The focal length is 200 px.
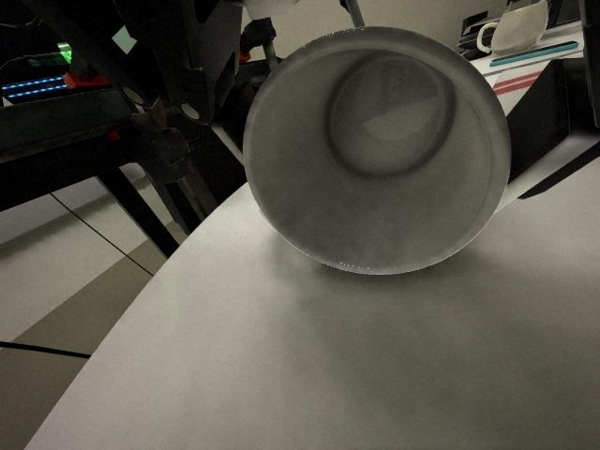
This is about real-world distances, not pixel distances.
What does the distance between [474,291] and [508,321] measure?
1.3cm

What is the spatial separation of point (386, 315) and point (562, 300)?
0.057 meters

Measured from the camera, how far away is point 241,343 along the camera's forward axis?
3.39 inches

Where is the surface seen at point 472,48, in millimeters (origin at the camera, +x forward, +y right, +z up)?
(1022, 873, 892)

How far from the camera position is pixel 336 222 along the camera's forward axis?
4.48 inches

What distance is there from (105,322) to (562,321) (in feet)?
5.767

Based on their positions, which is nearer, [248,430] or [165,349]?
[248,430]

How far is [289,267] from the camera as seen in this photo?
11.5cm

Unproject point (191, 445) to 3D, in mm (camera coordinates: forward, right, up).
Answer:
(63, -34, -69)

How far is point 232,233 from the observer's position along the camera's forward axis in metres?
0.163

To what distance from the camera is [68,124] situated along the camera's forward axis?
16.8cm

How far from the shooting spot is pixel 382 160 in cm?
14.3

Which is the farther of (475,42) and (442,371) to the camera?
(475,42)

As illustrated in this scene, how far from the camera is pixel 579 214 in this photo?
9.5 cm

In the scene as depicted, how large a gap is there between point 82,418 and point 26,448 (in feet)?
0.061

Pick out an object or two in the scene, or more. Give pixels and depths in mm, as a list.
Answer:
- cream mug [518,31]: 576 mm
- white mug [343,143]: 147 mm

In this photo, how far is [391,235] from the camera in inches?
3.80
